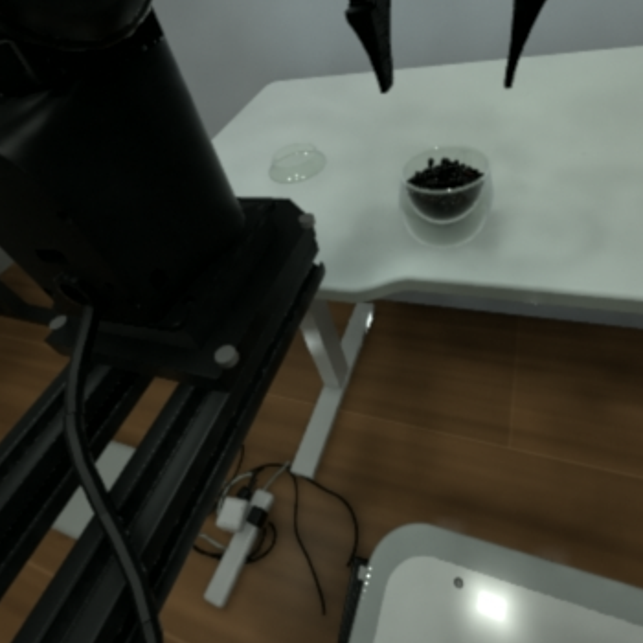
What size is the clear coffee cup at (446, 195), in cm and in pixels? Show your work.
Actual size ≈ 11.2 cm
Edge pixels: (446, 145), (446, 247)
Size in the image = 247 − 145 = 102 px
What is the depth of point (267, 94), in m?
0.867
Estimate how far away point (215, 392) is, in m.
0.182
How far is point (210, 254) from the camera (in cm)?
18.6
